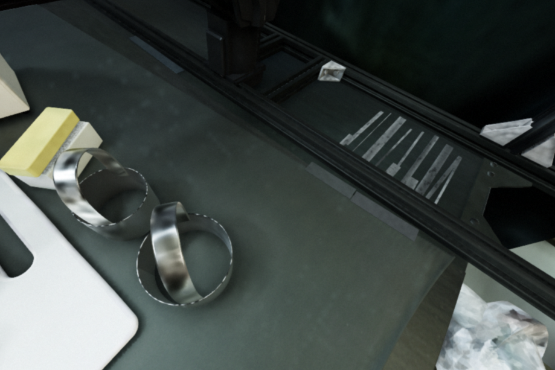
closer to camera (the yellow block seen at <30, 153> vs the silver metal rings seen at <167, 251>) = The silver metal rings
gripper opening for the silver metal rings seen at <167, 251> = 6.7 centimeters
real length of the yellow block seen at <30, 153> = 7.5 centimeters
